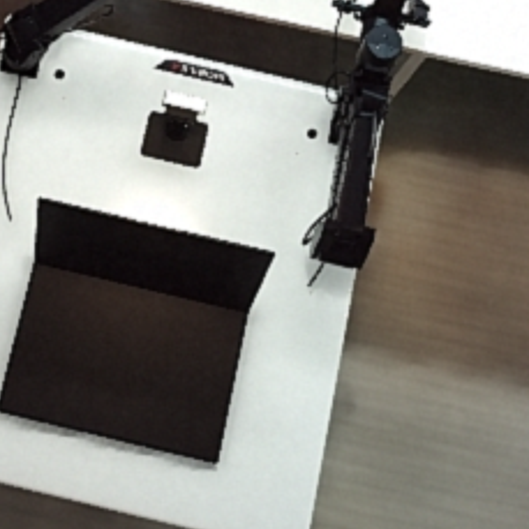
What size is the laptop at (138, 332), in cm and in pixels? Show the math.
Real span ≈ 37.8 cm
Edge pixels: (23, 306), (239, 356)
Span in the image = √((239 − 23)² + (356 − 306)²) = 222 px
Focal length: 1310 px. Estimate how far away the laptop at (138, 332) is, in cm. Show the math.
Depth = focal length × real span / span in the image = 1310 × 37.8 / 222 = 223.1 cm
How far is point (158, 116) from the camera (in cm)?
235.6
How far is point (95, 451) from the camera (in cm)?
218.6
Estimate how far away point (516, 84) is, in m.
3.199
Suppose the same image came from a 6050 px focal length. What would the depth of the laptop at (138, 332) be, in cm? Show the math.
Depth = focal length × real span / span in the image = 6050 × 37.8 / 222 = 1030.1 cm
